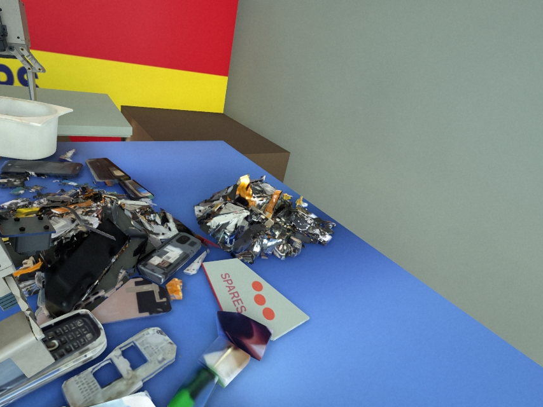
What depth would a depth sensor at the camera report for the dark scrap at [143, 248]? In m, please. A rough figure will do. Leave out the unit.
Answer:
0.48
Which object lies further away from the lens, the white plastic tub at [23, 125] or the dark phone at [83, 273]?
Answer:
white plastic tub
Tell me if the spot at pixel [63, 282] is beyond 0.2 m from the camera. Write 1 for yes and 0 for no.
Answer:
1
Check whether the distance from the camera to the spot at pixel [290, 205] exceeds 1 m. Write 1 for yes and 0 for no.
Answer:
0
Looking from the camera, how much further away is the spot at pixel [337, 59] than the spot at pixel [507, 250]? In m, please. A rough figure will do. Leave out the unit.
Answer:
0.33
Estimate the camera's range to the spot at pixel [117, 358]. In m, please. A rough figure will do. Leave out the unit.
Answer:
0.33
What's the camera depth reading for the spot at pixel [528, 290]? In m, please. A rough figure will do. Leave out the unit.
Answer:
0.78
